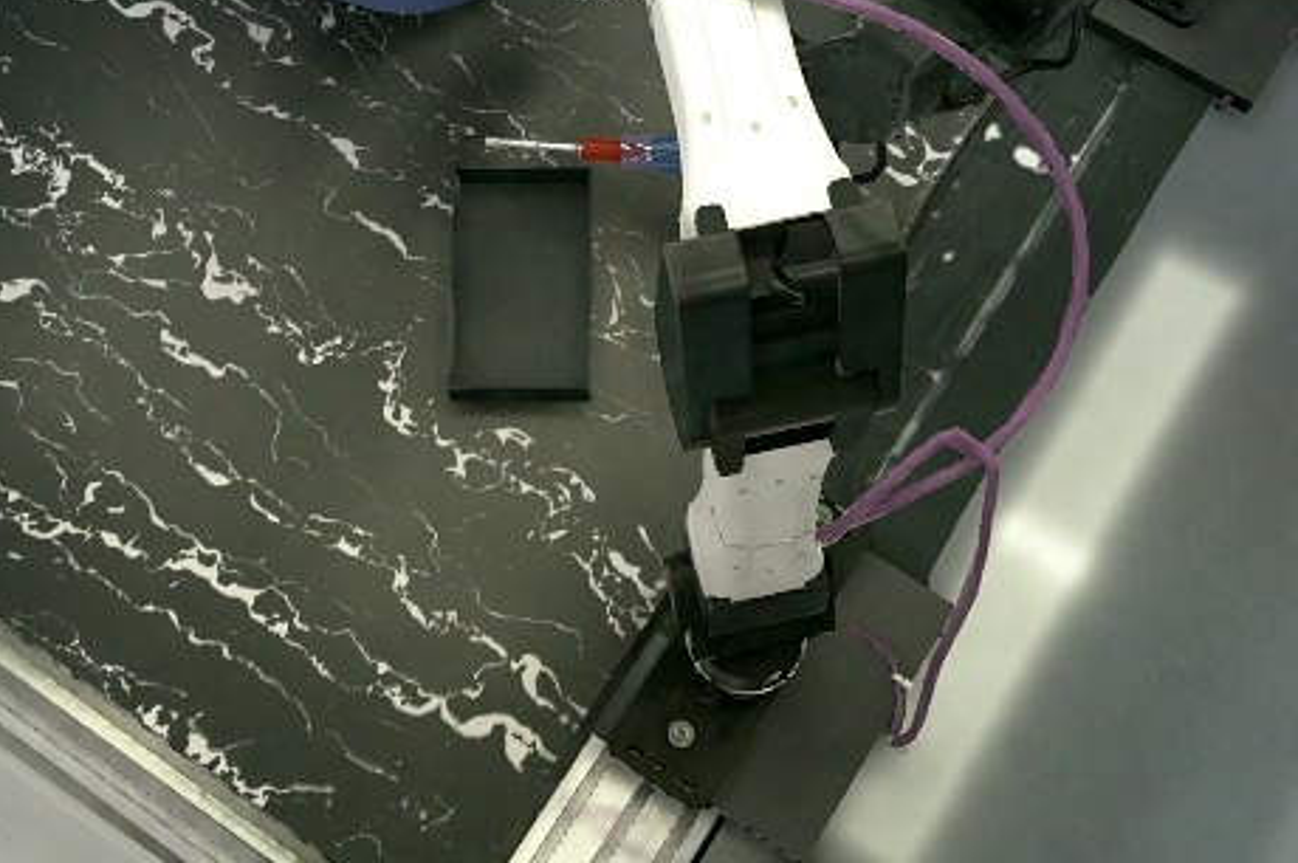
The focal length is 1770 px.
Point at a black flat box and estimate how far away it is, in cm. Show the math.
Location: (531, 252)
Edges: (451, 281), (592, 285)
Size in the image = sqrt((592 - 451)**2 + (285 - 281)**2) = 141 px
Physical size ~ 9.2 cm
Depth = focal length * physical size / size in the image = 1770 * 9.2 / 141 = 115.5 cm
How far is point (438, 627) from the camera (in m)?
1.091
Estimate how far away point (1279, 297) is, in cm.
115.2
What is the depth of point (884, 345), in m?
0.698
